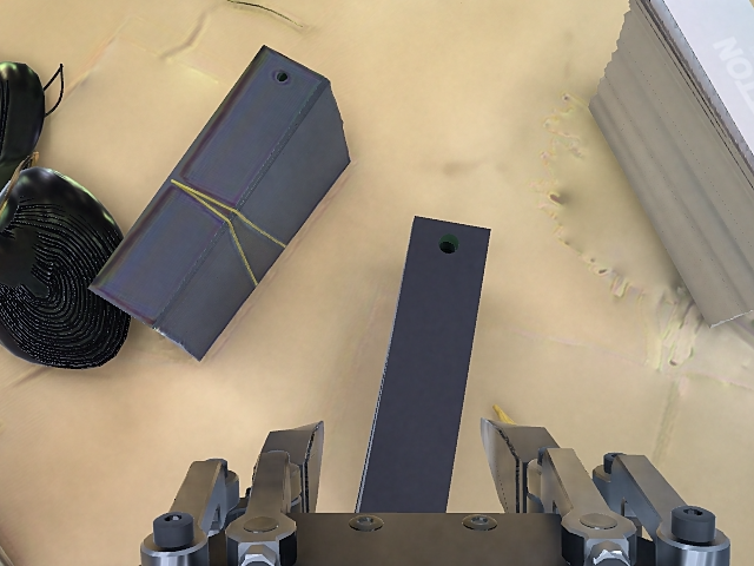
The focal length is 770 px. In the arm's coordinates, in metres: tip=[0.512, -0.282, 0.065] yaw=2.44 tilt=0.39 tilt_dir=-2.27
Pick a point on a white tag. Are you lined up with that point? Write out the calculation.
White tag: at (695, 65)
Going straight down, the gripper lands at: (397, 443)
Offset right in the image ≈ 0.116 m
Offset up in the image ≈ 0.134 m
Image right, in the arm's axes = (cos(yaw), sin(yaw)) = (cos(2.44), sin(2.44)) = (-0.764, 0.645)
Image up, in the arm's axes = (-sin(yaw), cos(yaw)) = (-0.645, -0.764)
Move = offset right · image right + offset up · image up = 0.116 · (-0.764, 0.645) + 0.134 · (-0.645, -0.764) = (-0.175, -0.028) m
Goal = tip + move = (0.512, -0.282) + (-0.175, -0.028) = (0.337, -0.310) m
Distance to move = √((-0.175)² + (-0.028)²) = 0.177 m
Lined up (within 0.02 m)? 0.177 ≥ 0.02, so no
